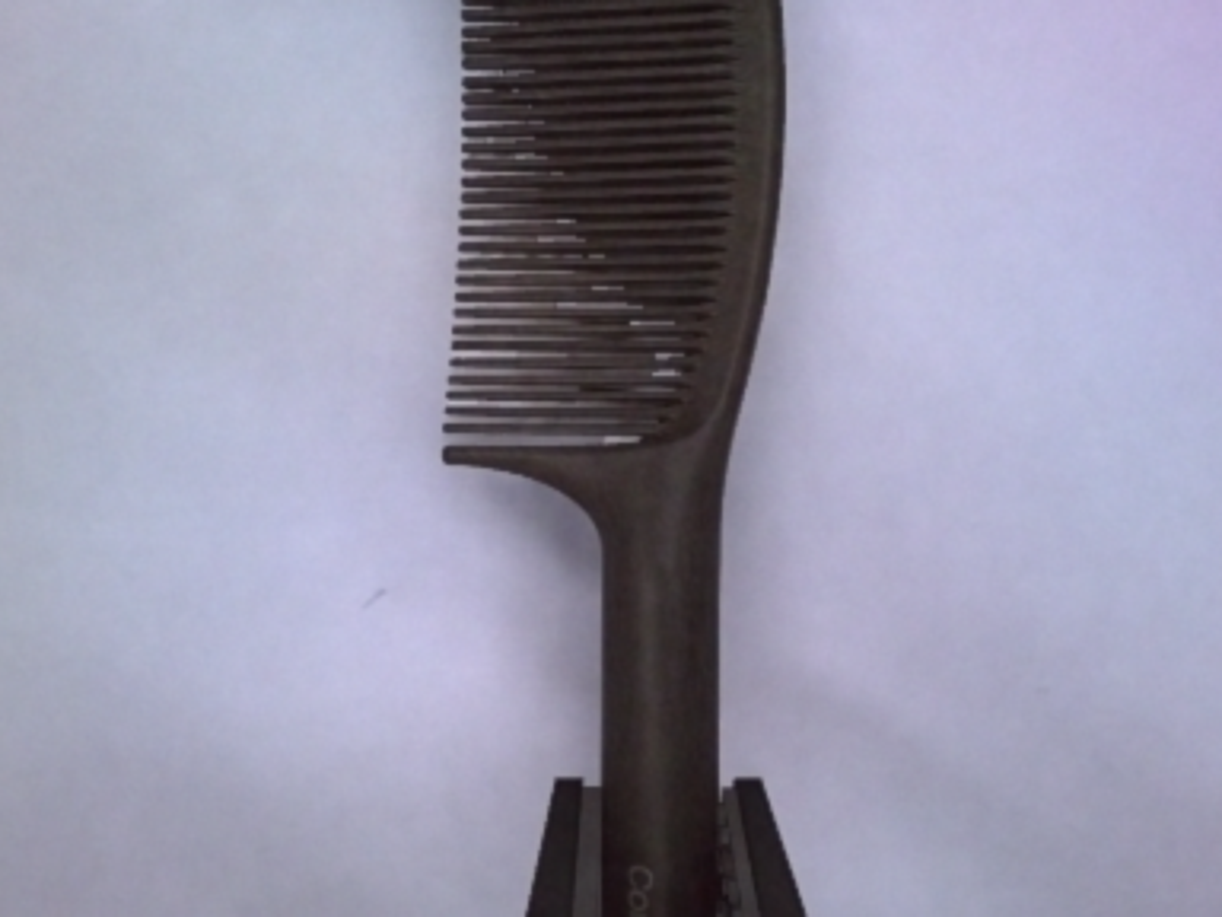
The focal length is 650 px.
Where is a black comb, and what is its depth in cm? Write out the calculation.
Location: (653, 116)
Edges: (442, 447), (728, 460)
Size in pixels = √((728 − 442)² + (460 − 447)²) = 286 px
Real size ≈ 4.5 cm
Distance = focal length × real size / size in pixels = 650 × 4.5 / 286 = 10.2 cm
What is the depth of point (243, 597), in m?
0.142
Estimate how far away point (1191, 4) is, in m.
0.133
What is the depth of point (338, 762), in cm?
14.4
